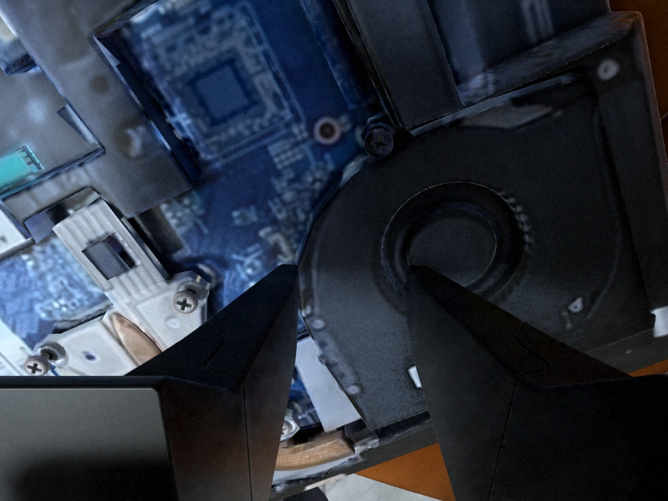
From the camera's point of view, is the surface at (87, 468) or the surface at (317, 51) farther away? Reply in plain English.

It would be the surface at (317, 51).

farther from camera: the surface at (396, 383) than the surface at (501, 8)?

Yes.

How far into the scene is the screw at (376, 146), counting from the camera (centimeters)? Reply in plain English.

Depth: 10.2 cm.

What's the 3D distance the screw at (376, 146) to the surface at (391, 16) (centimeters)? Reply in plain English.

2.5 cm

Depth estimate for the surface at (115, 173), please. Measure in centimeters. Reply in plain English.

About 10.7 cm from the camera.

Can you estimate how far the surface at (501, 8) is from the surface at (87, 468) (centimeters)? Reply in plain English.

About 11.7 cm.

